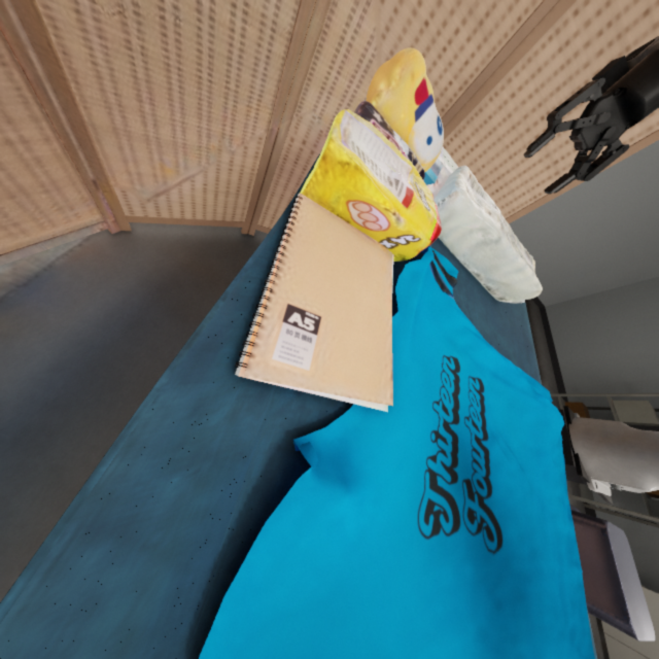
(1) What depth does the camera see point <632, 473> at? Tell me briefly.
Solution: Maybe 440 mm.
(2) In terms of distance to the camera, which is greater: the brown spiral notebook at pixel <347, 317> or the white tissue pack at pixel <480, 243>? Answer in a sentence.
Solution: The white tissue pack is the more distant one.
(3) Estimate how far from the lens point <570, 539> is. Tell me briefly.
Solution: About 360 mm from the camera.
(4) Judge whether the yellow plush toy at pixel <407, 106> lies more than 220 mm away from the camera. Answer yes or no.
Solution: Yes
